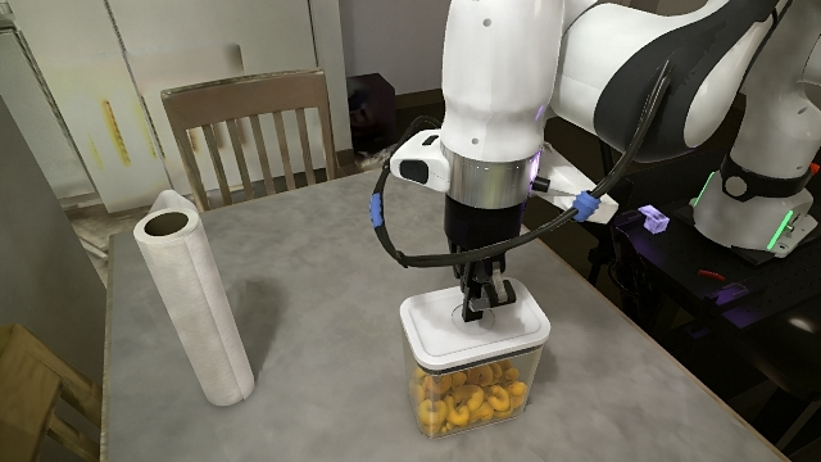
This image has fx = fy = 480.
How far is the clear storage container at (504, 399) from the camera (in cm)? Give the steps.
Physical span ≈ 15.3 cm
Opposite edges: (405, 378), (527, 397)
Span in pixels = √((527 - 405)² + (397 - 378)²) = 123 px
Distance = focal length · physical span / span in pixels = 480 · 15.3 / 123 = 59.7 cm
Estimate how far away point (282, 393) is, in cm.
66.1
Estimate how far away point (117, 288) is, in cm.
83.2
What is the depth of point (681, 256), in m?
0.876
